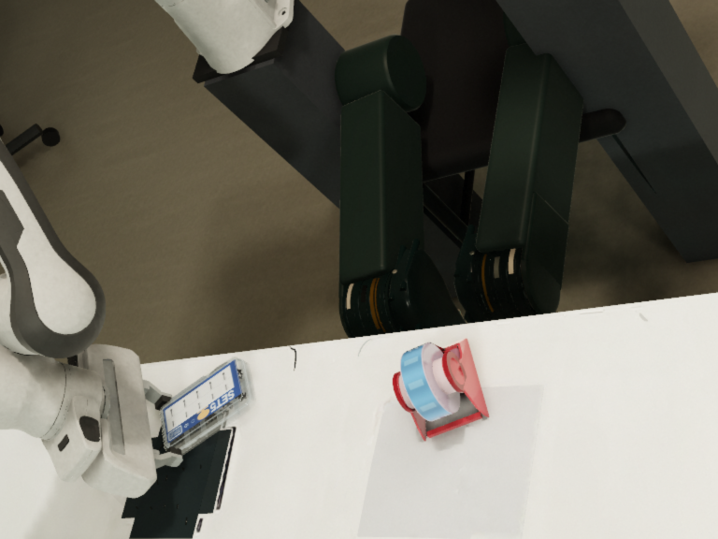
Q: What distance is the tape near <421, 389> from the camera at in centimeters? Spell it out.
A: one hundred four centimetres
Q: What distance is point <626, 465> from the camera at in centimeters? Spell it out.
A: ninety-six centimetres
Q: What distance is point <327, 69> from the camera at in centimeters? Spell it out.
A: one hundred seventy centimetres
